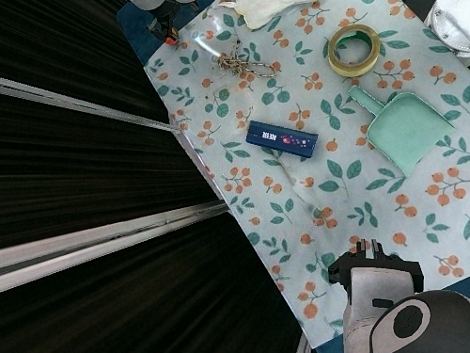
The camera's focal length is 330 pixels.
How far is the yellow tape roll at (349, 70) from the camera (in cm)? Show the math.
Actual size ≈ 10.9 cm
Edge pixels: (353, 24), (353, 76)
Size in the image = 76 − 24 = 52 px
Depth = focal length × actual size ÷ size in the image = 330 × 10.9 ÷ 52 = 69.2 cm
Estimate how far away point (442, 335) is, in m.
0.263
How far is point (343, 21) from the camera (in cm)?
76.9
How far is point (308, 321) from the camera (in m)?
0.764
